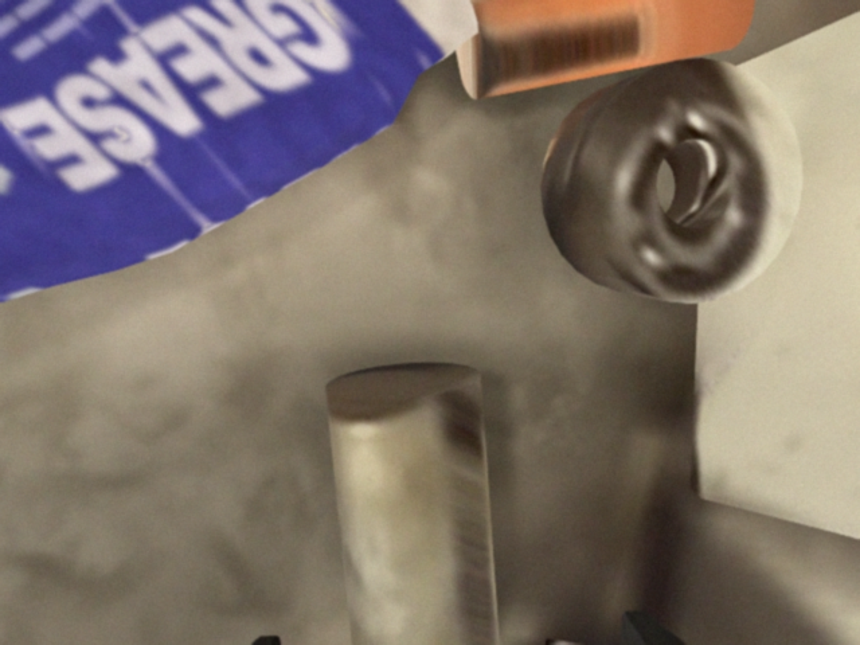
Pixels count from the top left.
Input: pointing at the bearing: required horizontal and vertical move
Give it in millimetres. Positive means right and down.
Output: [+35, -58]
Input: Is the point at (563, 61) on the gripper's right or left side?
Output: right
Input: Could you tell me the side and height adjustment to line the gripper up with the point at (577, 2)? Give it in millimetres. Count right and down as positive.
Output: [+27, -89]
